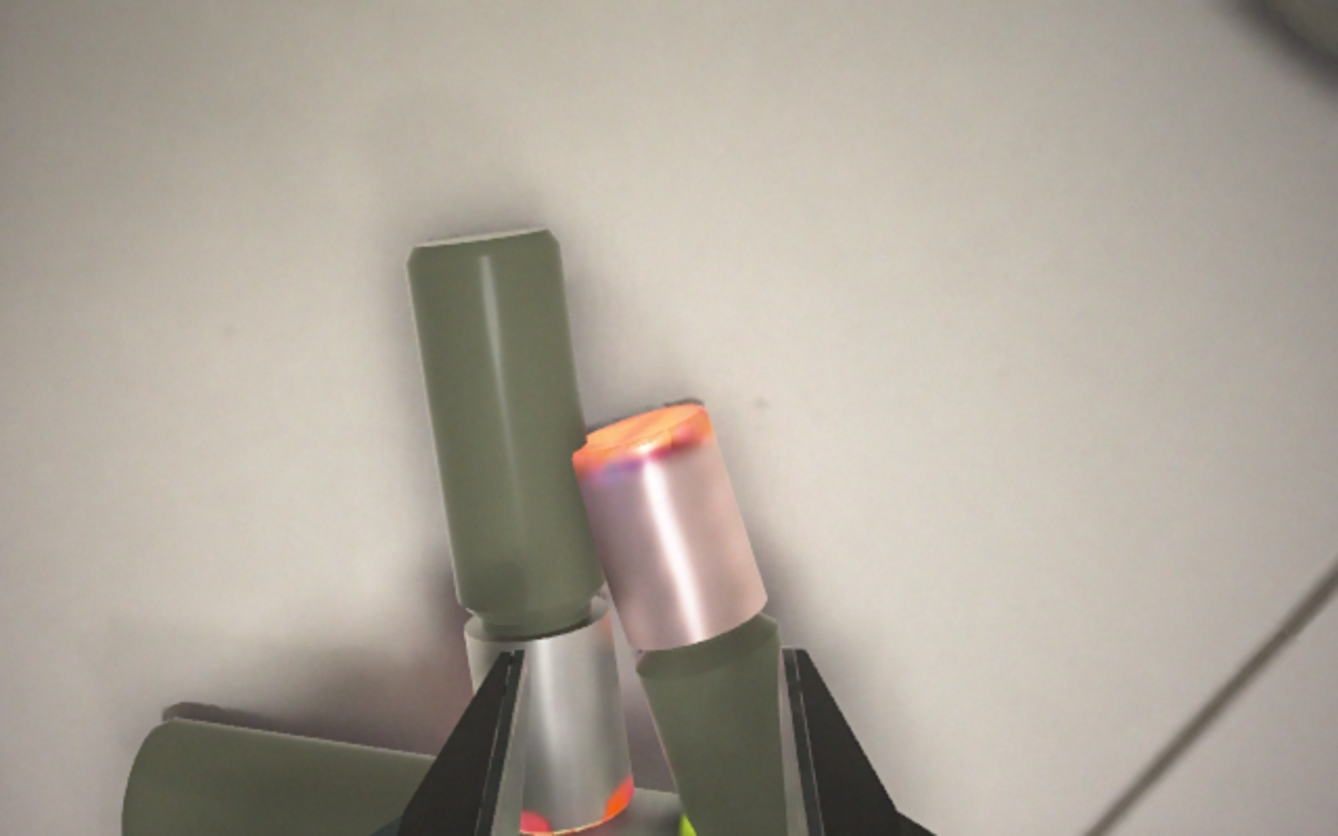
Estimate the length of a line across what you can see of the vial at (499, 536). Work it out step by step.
True size ≈ 1.8 cm
Edge pixels: (449, 545), (589, 522)
Size in pixels = √((589 − 449)² + (545 − 522)²) = 142 px
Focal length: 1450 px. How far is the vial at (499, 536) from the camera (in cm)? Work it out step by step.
Distance from the camera = focal length × true size ÷ size in pixels = 1450 × 1.8 ÷ 142 = 18.4 cm
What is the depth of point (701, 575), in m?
0.18
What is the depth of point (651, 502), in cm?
18.0
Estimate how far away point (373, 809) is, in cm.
19.2
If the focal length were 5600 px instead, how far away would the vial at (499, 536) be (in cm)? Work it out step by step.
Distance from the camera = focal length × true size ÷ size in pixels = 5600 × 1.8 ÷ 142 = 71.0 cm
